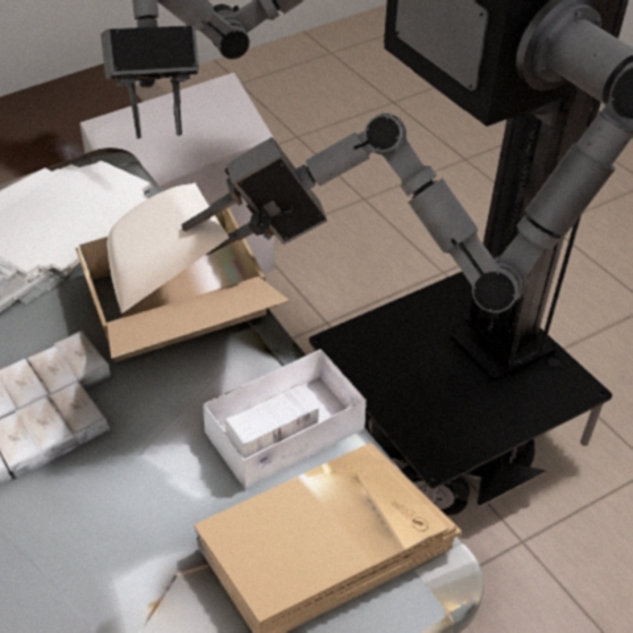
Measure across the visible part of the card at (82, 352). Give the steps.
Real size ~ 5.1 cm
Endpoints: (67, 363), (93, 345)
Size in pixels = sqrt((93 - 67)**2 + (363 - 345)**2) = 32 px
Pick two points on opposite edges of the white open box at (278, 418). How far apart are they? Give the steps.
Real size ~ 21.6 cm
Endpoints: (217, 449), (350, 383)
Size in pixels = sqrt((350 - 217)**2 + (449 - 383)**2) = 148 px
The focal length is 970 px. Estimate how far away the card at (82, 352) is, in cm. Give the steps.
Depth = focal length * real size / size in pixels = 970 * 5.1 / 32 = 154.6 cm
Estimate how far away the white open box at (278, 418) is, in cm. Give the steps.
Depth = focal length * real size / size in pixels = 970 * 21.6 / 148 = 141.6 cm
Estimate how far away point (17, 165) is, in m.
3.23
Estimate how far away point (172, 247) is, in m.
1.45
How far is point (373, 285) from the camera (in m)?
2.93
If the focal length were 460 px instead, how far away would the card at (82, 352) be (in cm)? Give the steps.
Depth = focal length * real size / size in pixels = 460 * 5.1 / 32 = 73.3 cm
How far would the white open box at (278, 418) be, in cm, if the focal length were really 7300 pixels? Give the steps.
Depth = focal length * real size / size in pixels = 7300 * 21.6 / 148 = 1065.4 cm
